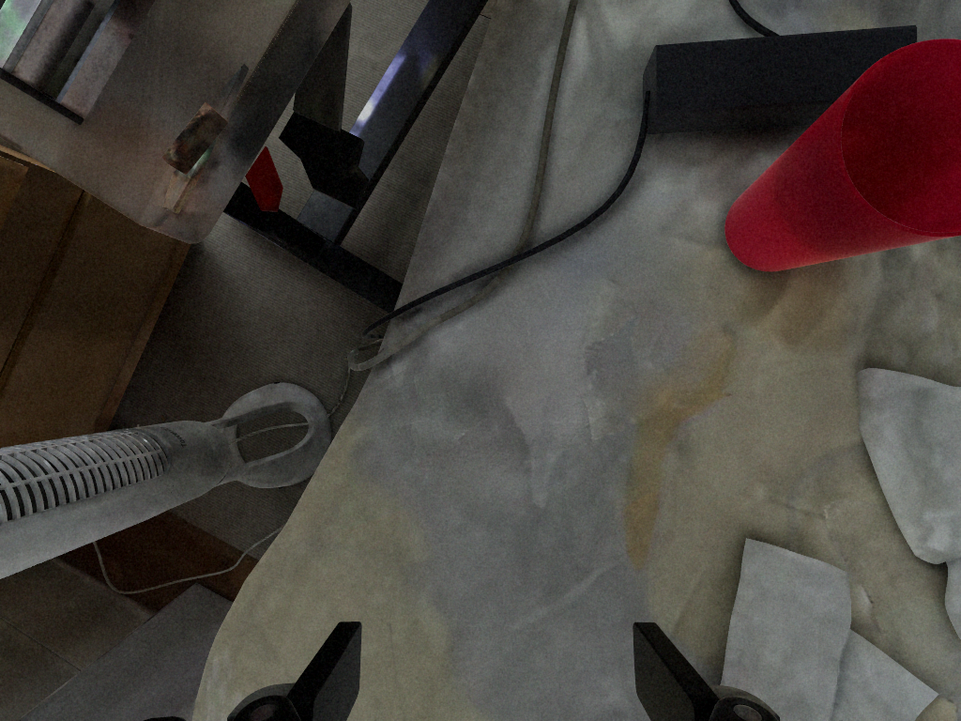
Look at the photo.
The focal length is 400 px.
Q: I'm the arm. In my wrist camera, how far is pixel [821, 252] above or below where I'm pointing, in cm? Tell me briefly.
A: Pixel [821, 252] is 15.5 centimetres up.
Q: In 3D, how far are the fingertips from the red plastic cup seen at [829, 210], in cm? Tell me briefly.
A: roughly 21.8 centimetres
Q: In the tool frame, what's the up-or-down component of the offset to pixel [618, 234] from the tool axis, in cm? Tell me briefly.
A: That's 20.1 centimetres up, gripper frame.
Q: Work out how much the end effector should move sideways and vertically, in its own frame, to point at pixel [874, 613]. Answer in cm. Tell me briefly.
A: Move 26.0 centimetres to the right and 5.9 centimetres down.
